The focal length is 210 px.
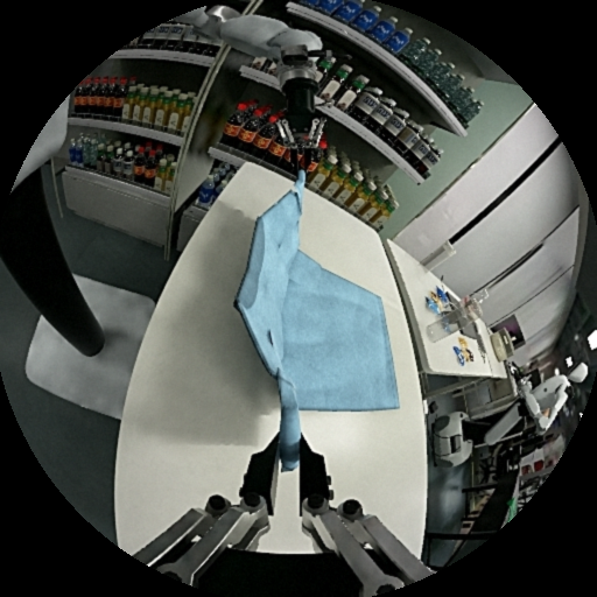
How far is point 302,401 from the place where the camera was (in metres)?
0.27

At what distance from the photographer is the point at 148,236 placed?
96.8 cm

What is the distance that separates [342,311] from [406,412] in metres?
0.27

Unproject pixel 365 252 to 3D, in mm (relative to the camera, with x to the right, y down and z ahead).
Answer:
(213, -146, 638)

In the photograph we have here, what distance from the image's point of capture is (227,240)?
369mm

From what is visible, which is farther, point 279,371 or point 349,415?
point 349,415

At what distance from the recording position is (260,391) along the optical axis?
0.26 m

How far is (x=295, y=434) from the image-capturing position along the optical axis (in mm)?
104

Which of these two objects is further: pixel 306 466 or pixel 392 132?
pixel 392 132

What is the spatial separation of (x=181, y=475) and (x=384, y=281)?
648 mm

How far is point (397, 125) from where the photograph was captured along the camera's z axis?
56.3cm

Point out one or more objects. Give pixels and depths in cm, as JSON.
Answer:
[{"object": "cola bottle", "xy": [229, 128], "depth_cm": 60.4}, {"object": "tea bottle", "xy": [321, 175], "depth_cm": 77.0}]

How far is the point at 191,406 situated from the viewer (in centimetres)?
20.7

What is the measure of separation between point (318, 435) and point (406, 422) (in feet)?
0.77

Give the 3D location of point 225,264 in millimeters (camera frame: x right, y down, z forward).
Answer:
(-123, -58, 340)

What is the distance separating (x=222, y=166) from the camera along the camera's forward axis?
0.84 meters

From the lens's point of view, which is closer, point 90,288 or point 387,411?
point 387,411

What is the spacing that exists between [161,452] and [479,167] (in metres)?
2.09
